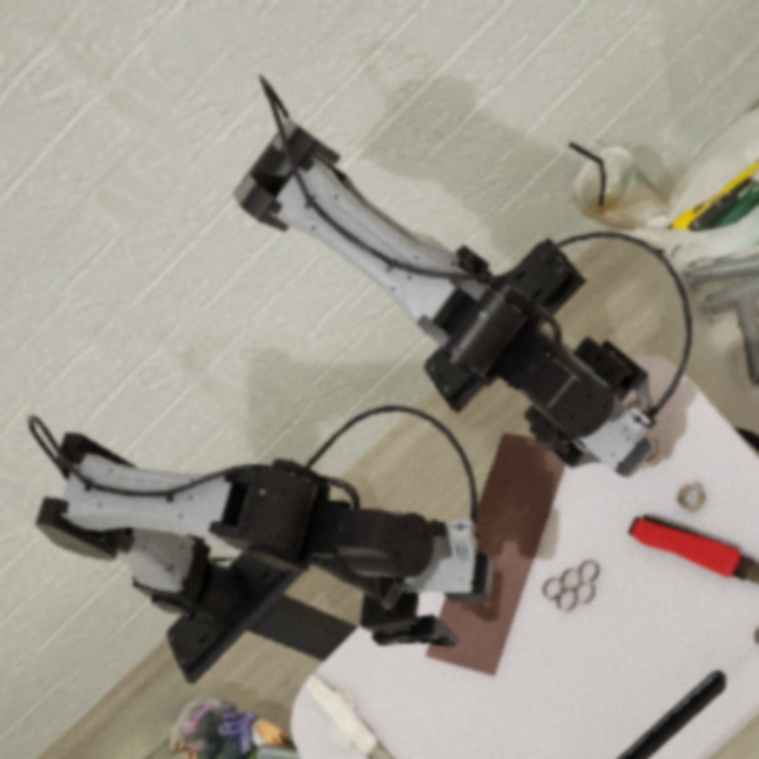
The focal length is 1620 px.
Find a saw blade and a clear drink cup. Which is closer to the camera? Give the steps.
Saw blade: pixel (335, 701), depth ~ 176.7 cm
Clear drink cup: pixel (636, 207), depth ~ 200.1 cm
Comparison: 176.7 < 200.1
Closer to the camera: saw blade
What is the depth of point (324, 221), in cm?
144.7
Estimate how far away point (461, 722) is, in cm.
166.5
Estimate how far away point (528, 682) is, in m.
1.633
